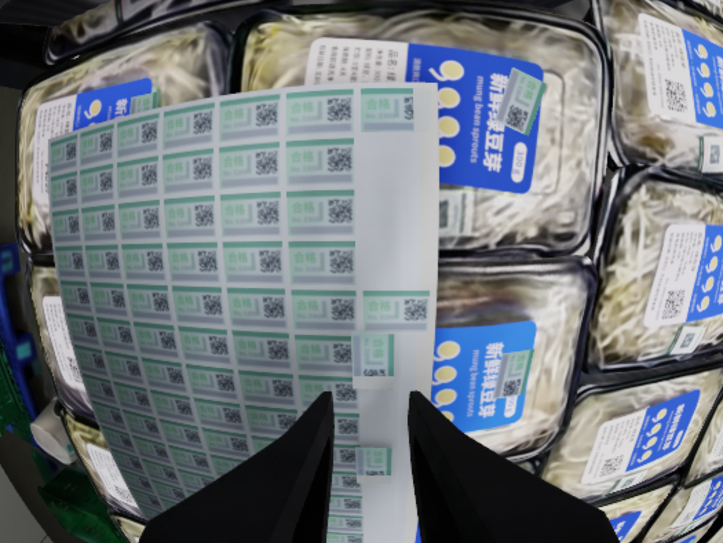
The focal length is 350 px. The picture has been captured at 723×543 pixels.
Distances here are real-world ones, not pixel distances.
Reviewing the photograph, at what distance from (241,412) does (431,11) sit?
207 millimetres

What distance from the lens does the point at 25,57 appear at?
293 mm

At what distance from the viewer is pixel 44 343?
0.170 m

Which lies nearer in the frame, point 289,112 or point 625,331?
point 289,112

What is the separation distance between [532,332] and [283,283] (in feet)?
0.363

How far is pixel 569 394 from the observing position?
0.551ft

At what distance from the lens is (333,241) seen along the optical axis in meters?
0.133

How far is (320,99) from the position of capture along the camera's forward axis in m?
0.121

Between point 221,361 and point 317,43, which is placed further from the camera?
point 221,361

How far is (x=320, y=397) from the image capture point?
3.94 inches

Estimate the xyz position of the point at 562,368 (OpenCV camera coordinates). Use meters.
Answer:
(0.105, 0.052, 0.159)

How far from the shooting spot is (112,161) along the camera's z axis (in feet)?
0.432

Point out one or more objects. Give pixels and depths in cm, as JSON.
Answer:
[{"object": "green sticker", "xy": [367, 375], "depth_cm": 14.3}, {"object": "sprout pack", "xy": [690, 498], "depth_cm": 19.5}]

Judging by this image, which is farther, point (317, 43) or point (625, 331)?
point (625, 331)

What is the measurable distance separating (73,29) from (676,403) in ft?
1.549

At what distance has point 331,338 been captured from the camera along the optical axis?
142 mm

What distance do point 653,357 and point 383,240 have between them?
188 millimetres

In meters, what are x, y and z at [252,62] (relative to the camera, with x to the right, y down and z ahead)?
(-0.048, -0.090, 0.130)
